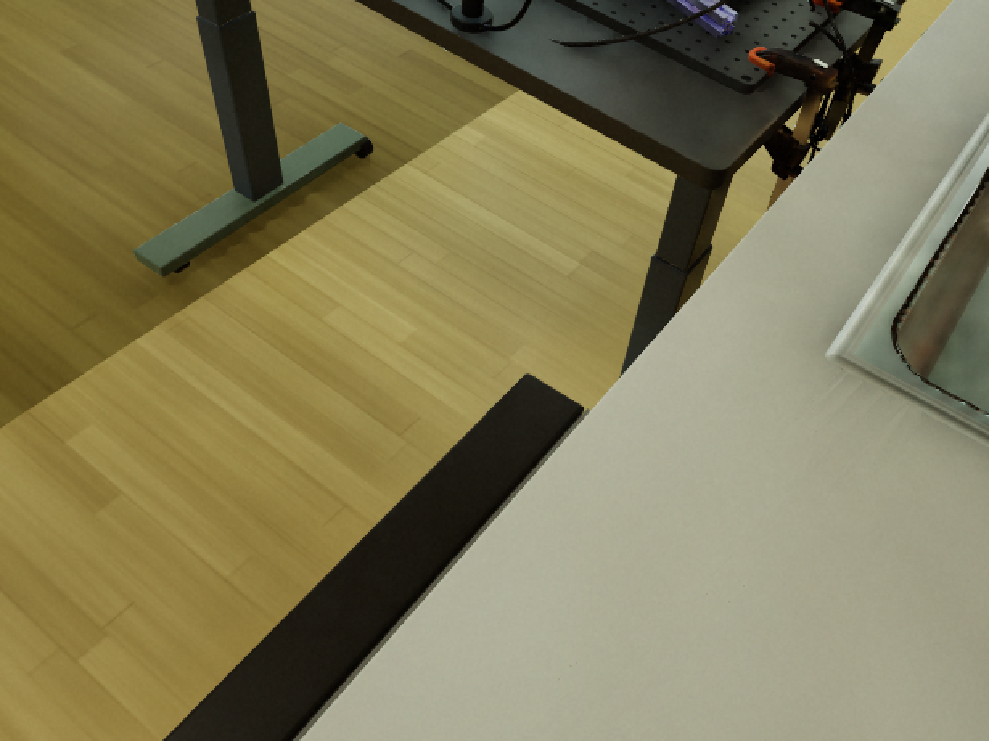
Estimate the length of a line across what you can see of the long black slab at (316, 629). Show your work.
Real size ~ 5.4 cm
Opposite edges: (293, 607), (355, 668)
Size in the image = sqrt((355 - 293)**2 + (668 - 607)**2) = 87 px
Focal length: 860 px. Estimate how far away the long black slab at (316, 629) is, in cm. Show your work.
Distance = focal length * real size / size in the image = 860 * 5.4 / 87 = 53.4 cm
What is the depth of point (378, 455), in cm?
159.7
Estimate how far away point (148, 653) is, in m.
1.33
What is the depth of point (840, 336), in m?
0.68
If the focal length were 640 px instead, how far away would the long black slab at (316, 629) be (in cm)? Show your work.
Distance = focal length * real size / size in the image = 640 * 5.4 / 87 = 39.7 cm
